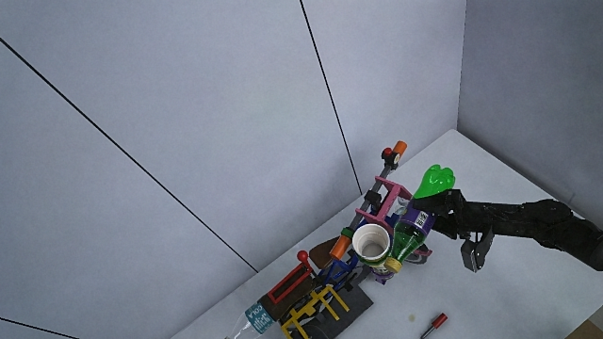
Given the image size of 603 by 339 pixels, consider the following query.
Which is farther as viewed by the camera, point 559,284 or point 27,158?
point 559,284

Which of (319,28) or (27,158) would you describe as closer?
(27,158)

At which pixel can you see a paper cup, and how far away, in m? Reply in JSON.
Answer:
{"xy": [379, 238], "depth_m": 0.793}

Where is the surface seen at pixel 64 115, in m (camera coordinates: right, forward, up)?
(-0.359, 0.568, 0.082)

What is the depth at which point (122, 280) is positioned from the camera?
2.800 feet

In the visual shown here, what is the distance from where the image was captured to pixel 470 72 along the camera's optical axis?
3.408ft

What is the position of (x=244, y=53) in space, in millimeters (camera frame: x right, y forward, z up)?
(-101, 664, 206)

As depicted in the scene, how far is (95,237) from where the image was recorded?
29.15 inches

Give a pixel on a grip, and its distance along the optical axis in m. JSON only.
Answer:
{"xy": [337, 255], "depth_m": 0.772}

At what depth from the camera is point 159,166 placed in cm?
71.6

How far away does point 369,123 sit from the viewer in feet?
3.242

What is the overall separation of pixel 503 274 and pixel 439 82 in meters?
0.533

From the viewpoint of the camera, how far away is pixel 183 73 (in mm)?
628

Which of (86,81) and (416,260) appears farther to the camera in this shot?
(416,260)

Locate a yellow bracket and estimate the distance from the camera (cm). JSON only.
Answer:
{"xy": [308, 307], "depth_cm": 84.4}

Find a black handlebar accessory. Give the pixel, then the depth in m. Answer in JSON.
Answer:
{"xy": [388, 153], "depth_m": 0.835}

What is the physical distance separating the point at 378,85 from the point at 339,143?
0.571 feet

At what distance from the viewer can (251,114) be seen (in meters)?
0.757

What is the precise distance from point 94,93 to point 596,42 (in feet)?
2.903

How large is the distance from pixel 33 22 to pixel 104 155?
233 millimetres

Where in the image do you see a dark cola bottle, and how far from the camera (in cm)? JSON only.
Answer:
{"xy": [259, 311], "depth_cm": 81.0}

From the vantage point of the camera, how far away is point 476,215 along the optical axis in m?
0.673

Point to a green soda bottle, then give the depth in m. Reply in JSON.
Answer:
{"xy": [407, 236], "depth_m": 0.707}
